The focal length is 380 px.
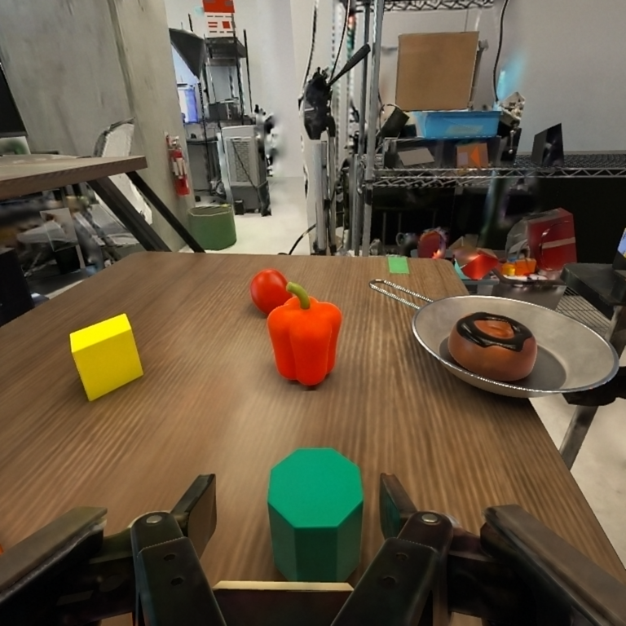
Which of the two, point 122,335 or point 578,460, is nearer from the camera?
point 122,335

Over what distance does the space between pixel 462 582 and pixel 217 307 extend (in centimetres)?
32.8

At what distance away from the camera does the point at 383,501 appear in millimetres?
145

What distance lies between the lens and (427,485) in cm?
19.7

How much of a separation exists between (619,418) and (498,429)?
1.356 meters

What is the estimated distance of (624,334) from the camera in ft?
1.129

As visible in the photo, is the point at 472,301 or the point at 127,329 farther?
the point at 472,301

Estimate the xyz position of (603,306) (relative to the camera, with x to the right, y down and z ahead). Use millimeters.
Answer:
(294, -7, 386)

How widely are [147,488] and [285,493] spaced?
94 mm

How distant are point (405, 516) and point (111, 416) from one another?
205mm

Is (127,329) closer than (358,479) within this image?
No

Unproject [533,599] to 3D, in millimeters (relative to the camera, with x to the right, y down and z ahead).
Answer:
(56, 72, 97)

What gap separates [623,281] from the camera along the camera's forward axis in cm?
32.3

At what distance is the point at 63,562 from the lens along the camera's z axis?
0.094 m

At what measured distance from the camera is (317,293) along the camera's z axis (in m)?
0.416

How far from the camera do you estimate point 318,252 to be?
1399 millimetres

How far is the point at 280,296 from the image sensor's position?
1.179 feet
